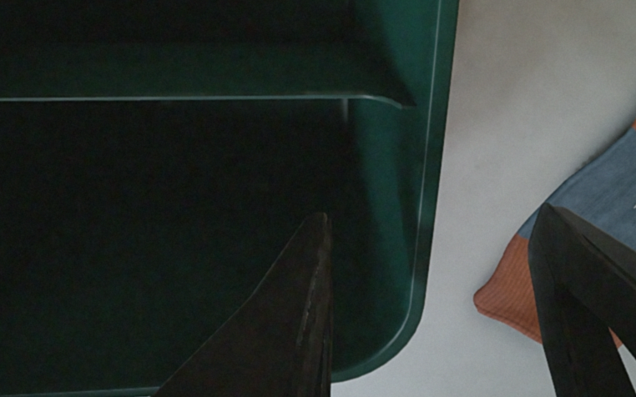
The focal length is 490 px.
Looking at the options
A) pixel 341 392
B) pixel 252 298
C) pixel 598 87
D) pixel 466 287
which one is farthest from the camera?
pixel 341 392

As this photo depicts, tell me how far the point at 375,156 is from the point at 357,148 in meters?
0.031

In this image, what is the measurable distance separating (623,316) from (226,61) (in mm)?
113

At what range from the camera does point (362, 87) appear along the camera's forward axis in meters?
0.108

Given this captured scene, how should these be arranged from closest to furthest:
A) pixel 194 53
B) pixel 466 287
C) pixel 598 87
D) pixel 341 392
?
pixel 194 53
pixel 598 87
pixel 466 287
pixel 341 392

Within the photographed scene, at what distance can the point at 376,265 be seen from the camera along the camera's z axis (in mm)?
134

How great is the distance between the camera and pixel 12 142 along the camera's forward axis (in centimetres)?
15.5

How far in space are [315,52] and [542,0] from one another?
0.081 metres

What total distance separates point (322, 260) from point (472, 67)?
0.410ft

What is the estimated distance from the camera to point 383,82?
112 mm

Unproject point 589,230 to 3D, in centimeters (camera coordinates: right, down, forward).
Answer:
(4.4, 0.5, 7.6)

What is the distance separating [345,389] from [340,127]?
13.2 centimetres

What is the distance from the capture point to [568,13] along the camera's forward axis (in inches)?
6.31

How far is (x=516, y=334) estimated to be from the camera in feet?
0.735

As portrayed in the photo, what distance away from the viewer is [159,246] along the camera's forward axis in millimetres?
163

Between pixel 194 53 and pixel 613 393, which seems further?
pixel 194 53

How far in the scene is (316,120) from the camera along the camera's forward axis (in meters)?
0.177

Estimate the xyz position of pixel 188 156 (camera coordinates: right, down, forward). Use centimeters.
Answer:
(-4.7, -1.6, 18.4)

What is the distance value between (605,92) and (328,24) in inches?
4.14

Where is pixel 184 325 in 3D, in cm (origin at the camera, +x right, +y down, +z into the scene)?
(-3.5, 3.4, 13.5)

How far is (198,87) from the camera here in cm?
11.0

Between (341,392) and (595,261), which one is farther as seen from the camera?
(341,392)

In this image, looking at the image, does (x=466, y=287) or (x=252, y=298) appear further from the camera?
(x=466, y=287)
